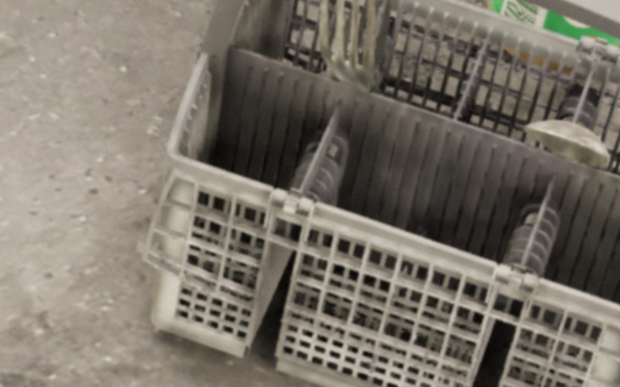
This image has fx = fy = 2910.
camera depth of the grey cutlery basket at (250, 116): 1.3m
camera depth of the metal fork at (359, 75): 1.2m
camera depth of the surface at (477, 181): 1.3m
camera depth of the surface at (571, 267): 1.3m
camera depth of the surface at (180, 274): 1.3m
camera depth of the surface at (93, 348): 1.3m
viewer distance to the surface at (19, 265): 1.3m
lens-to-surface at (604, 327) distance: 1.2m
